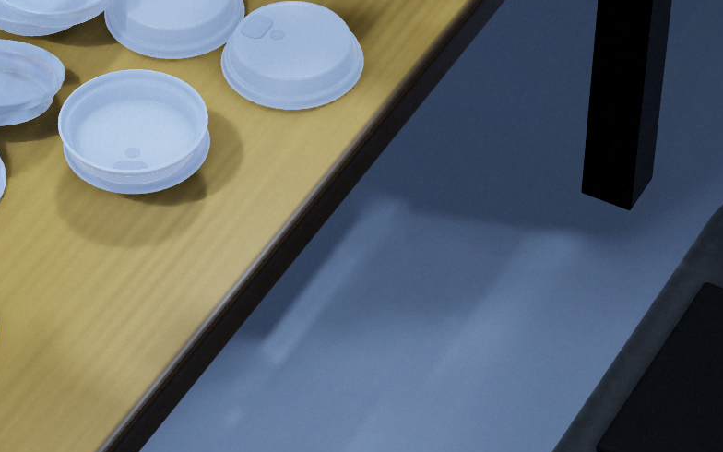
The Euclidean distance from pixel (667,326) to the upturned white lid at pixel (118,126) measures 0.76 m.
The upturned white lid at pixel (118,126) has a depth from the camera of 1.68 m.
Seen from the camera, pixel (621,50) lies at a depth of 2.56 m.
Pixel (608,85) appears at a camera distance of 2.60 m.
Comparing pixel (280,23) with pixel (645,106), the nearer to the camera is pixel (280,23).
